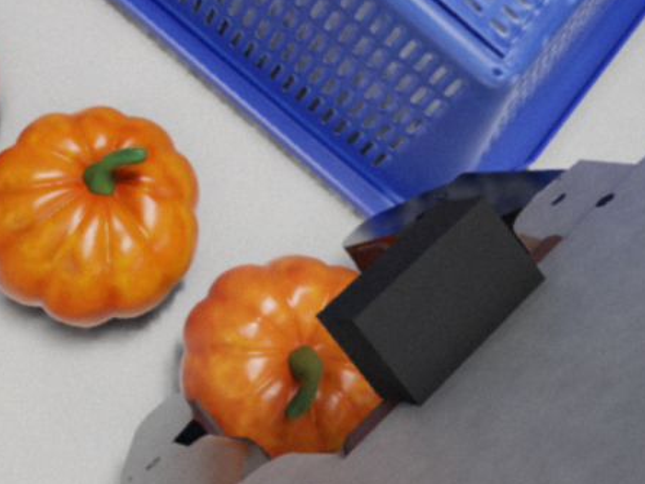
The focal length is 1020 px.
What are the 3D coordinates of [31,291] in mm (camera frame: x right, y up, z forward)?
(-105, -18, 374)

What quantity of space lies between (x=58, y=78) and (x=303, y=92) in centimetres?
10.7

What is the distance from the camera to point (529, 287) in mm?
221

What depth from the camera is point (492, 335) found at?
0.217 m

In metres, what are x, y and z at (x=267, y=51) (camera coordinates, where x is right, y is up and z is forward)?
(-0.023, 0.080, 0.423)

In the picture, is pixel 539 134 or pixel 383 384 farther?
pixel 539 134

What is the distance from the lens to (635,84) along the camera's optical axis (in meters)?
0.495

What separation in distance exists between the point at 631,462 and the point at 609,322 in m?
0.043

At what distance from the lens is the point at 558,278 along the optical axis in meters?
0.218

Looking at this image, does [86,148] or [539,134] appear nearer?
[86,148]

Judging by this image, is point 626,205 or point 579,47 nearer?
point 626,205

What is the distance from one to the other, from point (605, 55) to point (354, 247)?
19.3cm

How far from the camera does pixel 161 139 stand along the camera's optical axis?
1.271 feet

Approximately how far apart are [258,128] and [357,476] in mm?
263

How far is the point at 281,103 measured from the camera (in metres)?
0.444

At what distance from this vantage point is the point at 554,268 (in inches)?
8.83

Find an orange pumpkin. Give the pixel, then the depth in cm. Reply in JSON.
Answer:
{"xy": [51, 220], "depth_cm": 36.7}

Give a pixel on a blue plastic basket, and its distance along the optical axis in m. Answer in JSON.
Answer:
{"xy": [523, 96], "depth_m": 0.423}

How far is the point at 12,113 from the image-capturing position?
0.424 meters
